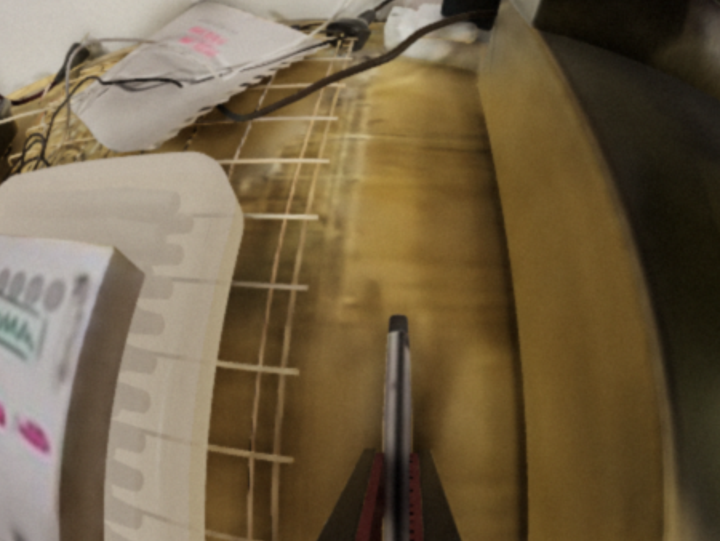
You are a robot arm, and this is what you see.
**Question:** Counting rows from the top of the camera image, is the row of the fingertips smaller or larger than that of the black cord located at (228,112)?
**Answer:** larger

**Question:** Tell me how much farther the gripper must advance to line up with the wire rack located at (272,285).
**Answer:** about 2.2 cm

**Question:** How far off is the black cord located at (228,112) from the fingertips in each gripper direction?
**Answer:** 10.3 cm left, 17.3 cm up, 4.8 cm forward

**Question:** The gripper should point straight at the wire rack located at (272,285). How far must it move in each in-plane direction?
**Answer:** 5.2 cm left, 7.1 cm up

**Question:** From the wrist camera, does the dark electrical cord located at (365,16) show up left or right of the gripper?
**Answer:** left

